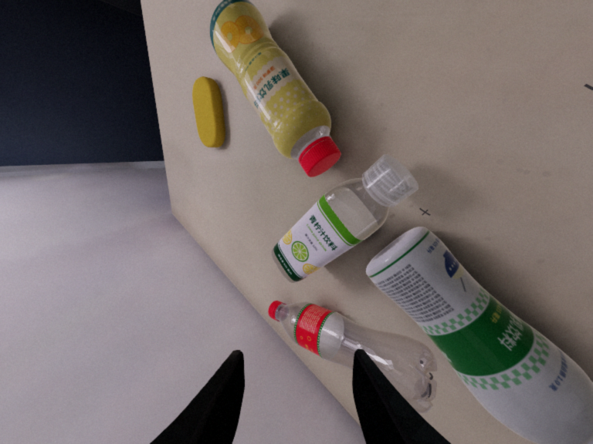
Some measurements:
**Can you estimate how far the spot at <485, 127> is from the juice bottle at <330, 218>?**
around 5.0 inches

**Relative to the camera, is the yellow block at <213, 124> farther off than the juice bottle at <330, 218>?**
yes

**Quick one: the yellow bottle at <236, 45> or the spot at <435, 422>, which is farther out from the camera?**
the spot at <435, 422>

